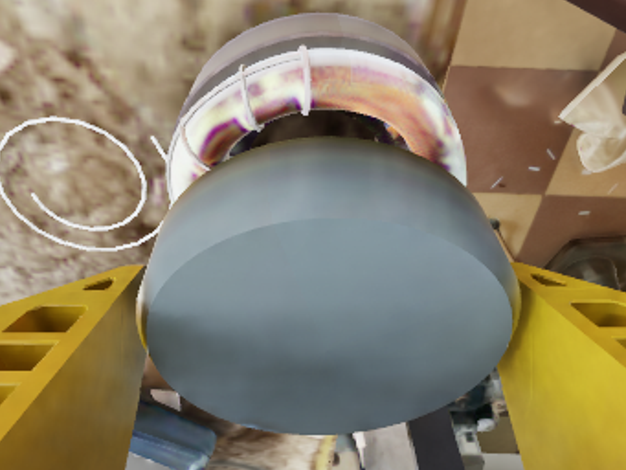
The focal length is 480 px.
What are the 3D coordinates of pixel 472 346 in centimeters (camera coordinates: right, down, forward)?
(3.2, 2.2, 10.4)

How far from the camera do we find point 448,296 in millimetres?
92

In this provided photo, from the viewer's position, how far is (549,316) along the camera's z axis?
9.5cm

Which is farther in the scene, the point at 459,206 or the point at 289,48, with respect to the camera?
the point at 289,48

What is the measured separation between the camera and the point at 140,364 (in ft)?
0.361

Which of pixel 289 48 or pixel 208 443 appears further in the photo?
pixel 208 443

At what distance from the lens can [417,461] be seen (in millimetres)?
489

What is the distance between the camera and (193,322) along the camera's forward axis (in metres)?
0.096

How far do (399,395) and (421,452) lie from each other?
0.423 m

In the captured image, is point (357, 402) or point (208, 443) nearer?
point (357, 402)

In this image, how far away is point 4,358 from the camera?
81mm

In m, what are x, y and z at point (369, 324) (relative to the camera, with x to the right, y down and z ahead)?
(0.011, 0.017, 0.097)

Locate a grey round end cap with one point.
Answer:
[351, 252]

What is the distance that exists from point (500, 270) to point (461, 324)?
14 mm

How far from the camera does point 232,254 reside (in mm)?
83

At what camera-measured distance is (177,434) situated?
288 mm

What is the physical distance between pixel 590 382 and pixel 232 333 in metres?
0.064

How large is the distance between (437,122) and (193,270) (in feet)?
0.230
